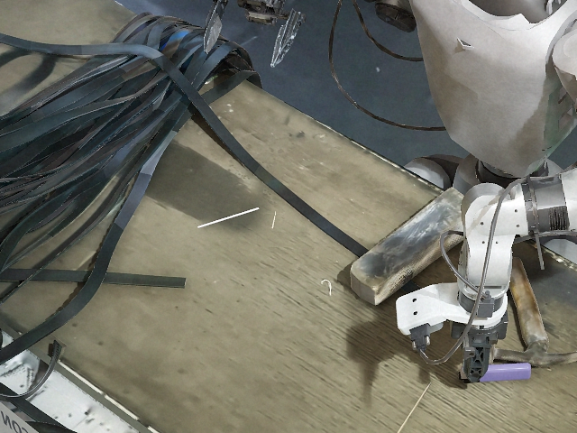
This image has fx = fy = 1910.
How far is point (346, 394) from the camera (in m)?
2.208
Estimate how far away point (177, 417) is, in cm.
219.9
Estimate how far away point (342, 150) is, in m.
2.477
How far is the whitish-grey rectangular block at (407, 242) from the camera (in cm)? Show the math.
Real size: about 5.8 cm
Edges: (397, 229), (426, 266)
Apparent size = sqrt((426 - 397)^2 + (266 - 229)^2) = 47 px
Distance from the camera = focal length * real size / apparent size = 1910 * 5.8 / 47 = 235.7 cm
